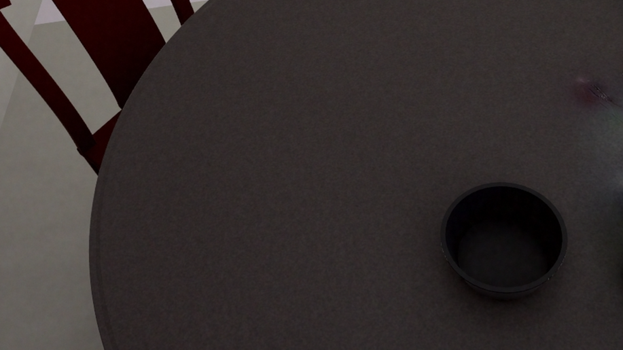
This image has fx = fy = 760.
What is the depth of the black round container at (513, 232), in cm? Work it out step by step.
True span ≈ 17.0 cm
Opposite edges: (461, 195), (546, 280)
Span in pixels = √((546 - 461)² + (280 - 195)²) = 120 px
Depth = focal length · true span / span in pixels = 760 · 17.0 / 120 = 107.7 cm
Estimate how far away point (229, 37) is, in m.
1.48
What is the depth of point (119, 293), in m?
1.14
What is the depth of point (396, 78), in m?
1.35
